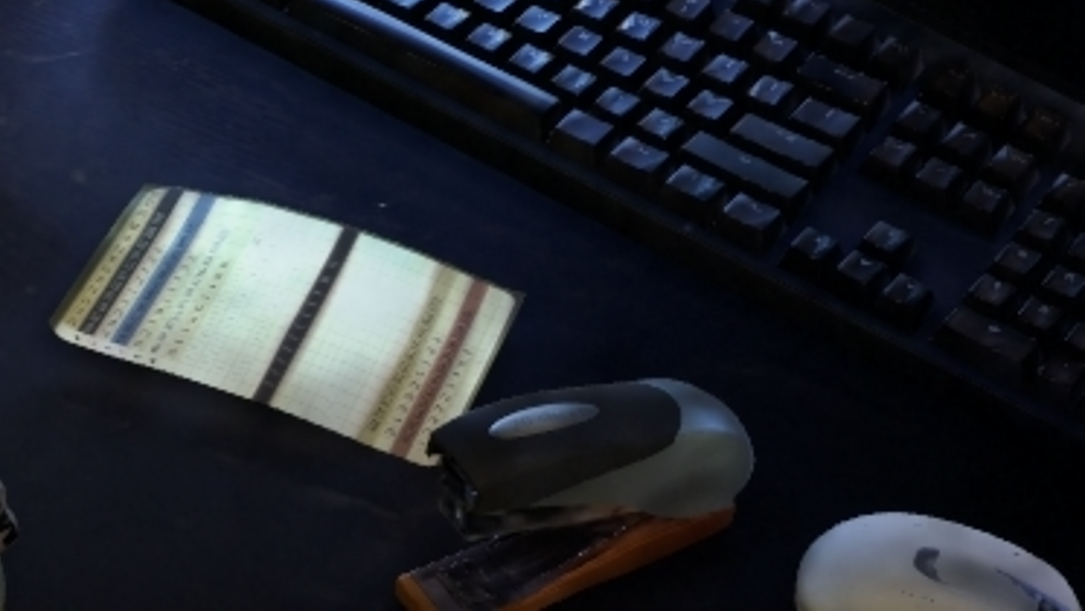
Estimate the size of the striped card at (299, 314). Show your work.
True size ≈ 14.9 cm
Endpoints: (99, 244), (482, 379)
Apparent size = √((482 - 99)² + (379 - 244)²) = 406 px
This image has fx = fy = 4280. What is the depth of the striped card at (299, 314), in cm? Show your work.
Depth = focal length × true size / apparent size = 4280 × 14.9 / 406 = 157.1 cm
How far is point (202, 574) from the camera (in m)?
1.449
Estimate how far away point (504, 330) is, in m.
1.546
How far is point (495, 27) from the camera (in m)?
1.633
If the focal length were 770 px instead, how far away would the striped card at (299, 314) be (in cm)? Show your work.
Depth = focal length × true size / apparent size = 770 × 14.9 / 406 = 28.3 cm
